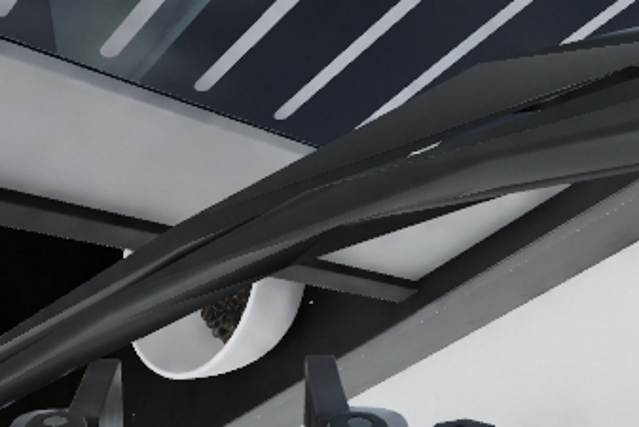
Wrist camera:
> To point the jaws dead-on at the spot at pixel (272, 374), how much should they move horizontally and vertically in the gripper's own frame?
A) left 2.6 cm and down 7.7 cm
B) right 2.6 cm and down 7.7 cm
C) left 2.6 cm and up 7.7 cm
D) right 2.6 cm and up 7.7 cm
B
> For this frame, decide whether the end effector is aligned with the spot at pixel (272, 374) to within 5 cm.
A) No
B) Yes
A
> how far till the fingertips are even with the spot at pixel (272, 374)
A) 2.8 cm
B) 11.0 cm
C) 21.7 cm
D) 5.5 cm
C
